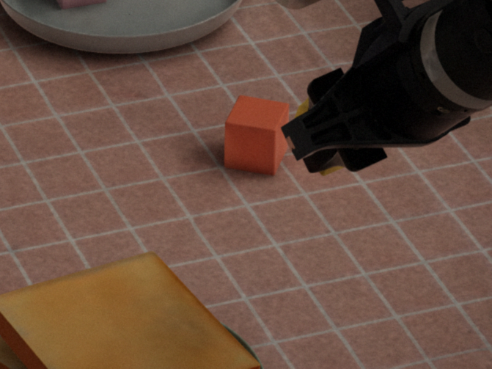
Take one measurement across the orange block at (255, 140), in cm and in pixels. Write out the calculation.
True size ≈ 4.8 cm
Opposite edges: (250, 171), (262, 99)
Size in the image = √((262 - 250)² + (171 - 99)²) = 73 px
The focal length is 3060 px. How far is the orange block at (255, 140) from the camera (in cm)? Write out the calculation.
Distance from the camera = focal length · true size / size in the image = 3060 · 4.8 / 73 = 201.2 cm
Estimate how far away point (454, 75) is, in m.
1.528
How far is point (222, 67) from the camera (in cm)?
205.9
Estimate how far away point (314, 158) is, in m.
1.664
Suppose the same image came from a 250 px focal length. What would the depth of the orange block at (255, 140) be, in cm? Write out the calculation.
Distance from the camera = focal length · true size / size in the image = 250 · 4.8 / 73 = 16.4 cm
